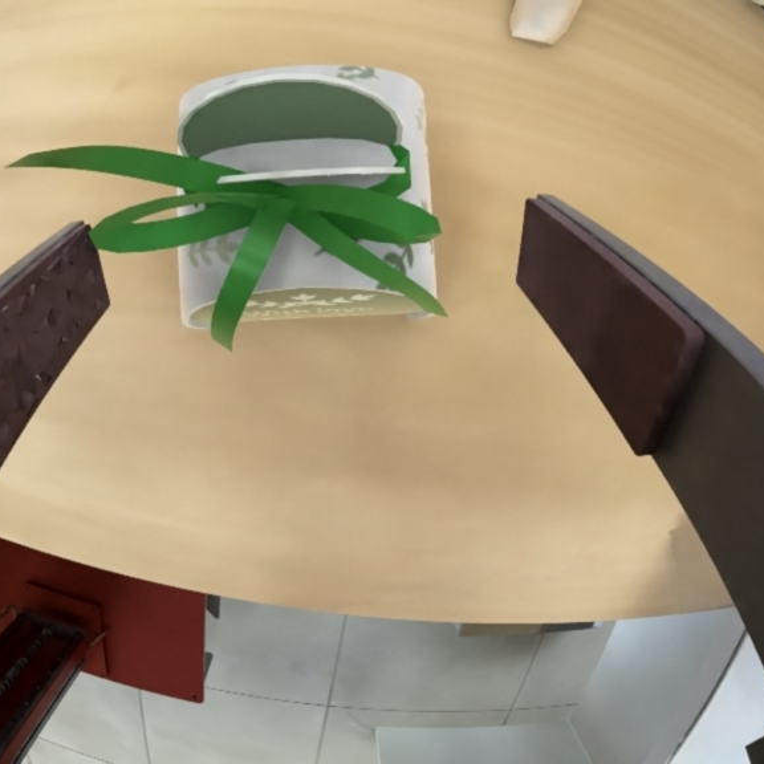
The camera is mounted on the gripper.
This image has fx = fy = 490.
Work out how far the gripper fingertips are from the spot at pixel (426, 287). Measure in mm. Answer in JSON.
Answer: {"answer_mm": 36}
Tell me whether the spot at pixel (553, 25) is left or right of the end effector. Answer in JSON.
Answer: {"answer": "right"}
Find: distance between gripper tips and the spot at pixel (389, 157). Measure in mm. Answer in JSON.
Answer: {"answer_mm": 25}
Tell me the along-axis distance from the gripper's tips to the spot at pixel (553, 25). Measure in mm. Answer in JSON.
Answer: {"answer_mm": 103}
